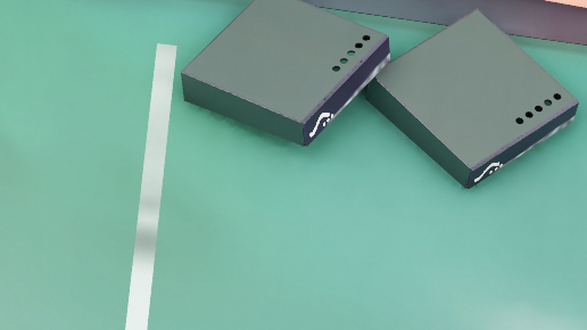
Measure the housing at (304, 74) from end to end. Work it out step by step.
Real span ≈ 11.2 cm
Endpoints: (214, 39), (355, 95)
Apparent span = √((355 − 214)² + (95 − 39)²) = 152 px
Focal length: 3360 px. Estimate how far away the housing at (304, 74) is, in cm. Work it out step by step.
Depth = focal length × real span ÷ apparent span = 3360 × 11.2 ÷ 152 = 247.6 cm
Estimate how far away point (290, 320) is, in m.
2.289
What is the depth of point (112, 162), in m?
2.366
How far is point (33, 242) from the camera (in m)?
2.314
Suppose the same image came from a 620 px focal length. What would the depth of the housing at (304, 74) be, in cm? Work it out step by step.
Depth = focal length × real span ÷ apparent span = 620 × 11.2 ÷ 152 = 45.7 cm
